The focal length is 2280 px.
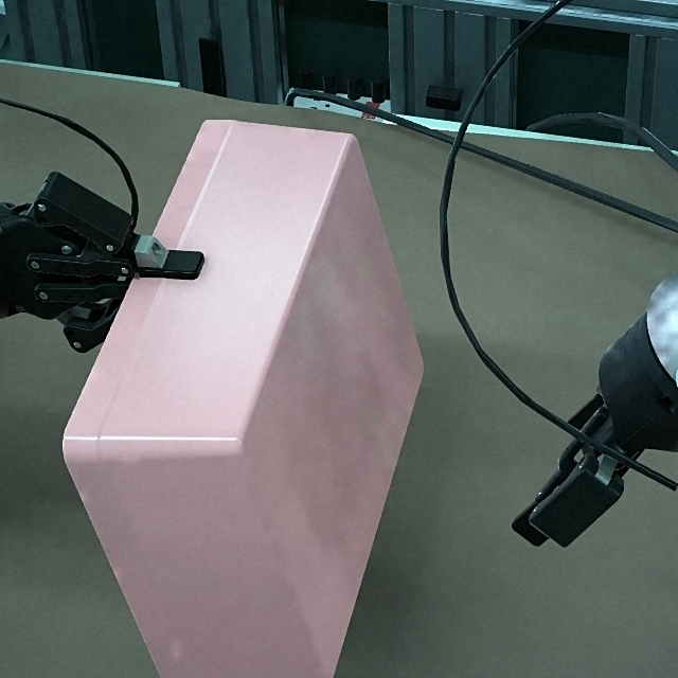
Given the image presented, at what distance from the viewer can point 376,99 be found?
89.85 inches

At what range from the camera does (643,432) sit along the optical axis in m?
1.28

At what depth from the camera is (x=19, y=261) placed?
1418 millimetres

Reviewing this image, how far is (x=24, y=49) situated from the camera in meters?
2.33

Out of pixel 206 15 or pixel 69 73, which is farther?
pixel 206 15

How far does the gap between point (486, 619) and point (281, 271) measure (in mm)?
346

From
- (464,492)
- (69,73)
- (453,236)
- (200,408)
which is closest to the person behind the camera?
(200,408)

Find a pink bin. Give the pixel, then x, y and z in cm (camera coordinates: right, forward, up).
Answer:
[202,535], at (-8.0, 133.7, -11.5)

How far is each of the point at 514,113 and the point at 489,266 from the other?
43.1 cm

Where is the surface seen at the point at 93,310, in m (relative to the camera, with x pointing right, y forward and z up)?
(-0.157, 1.456, 0.018)

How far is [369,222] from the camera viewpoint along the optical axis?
1514mm

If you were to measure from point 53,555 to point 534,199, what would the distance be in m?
0.53

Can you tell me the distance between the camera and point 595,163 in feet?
6.38

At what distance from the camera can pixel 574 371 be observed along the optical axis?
69.69 inches

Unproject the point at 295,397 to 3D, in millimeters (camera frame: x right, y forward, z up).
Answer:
(-26, 1371, -35)

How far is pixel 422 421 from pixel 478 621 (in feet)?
0.64

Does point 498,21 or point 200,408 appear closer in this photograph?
point 200,408

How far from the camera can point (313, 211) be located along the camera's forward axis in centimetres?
143.4
